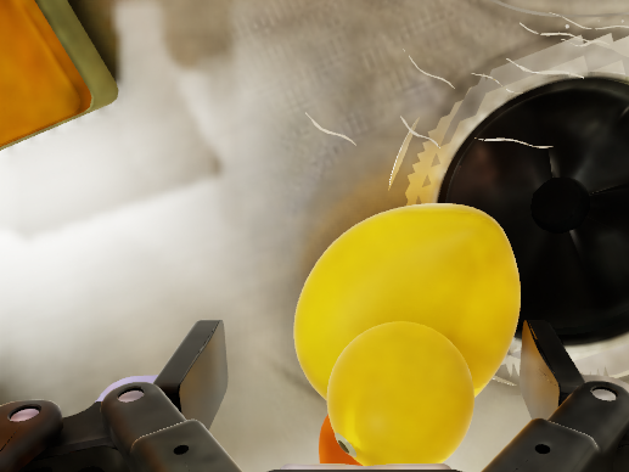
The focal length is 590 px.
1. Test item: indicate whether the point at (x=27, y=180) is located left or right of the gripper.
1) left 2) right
1
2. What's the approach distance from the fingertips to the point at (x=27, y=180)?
1.1 cm
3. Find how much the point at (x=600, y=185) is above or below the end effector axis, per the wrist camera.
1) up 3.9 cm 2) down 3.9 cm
1
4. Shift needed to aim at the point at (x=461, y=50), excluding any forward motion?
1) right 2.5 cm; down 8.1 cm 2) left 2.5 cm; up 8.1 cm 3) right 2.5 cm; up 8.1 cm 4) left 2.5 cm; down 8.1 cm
3
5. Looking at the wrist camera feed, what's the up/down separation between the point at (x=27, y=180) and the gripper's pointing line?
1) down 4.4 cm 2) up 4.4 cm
2
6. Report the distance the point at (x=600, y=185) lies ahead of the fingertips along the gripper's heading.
3.0 cm
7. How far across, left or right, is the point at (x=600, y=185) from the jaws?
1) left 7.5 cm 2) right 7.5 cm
2
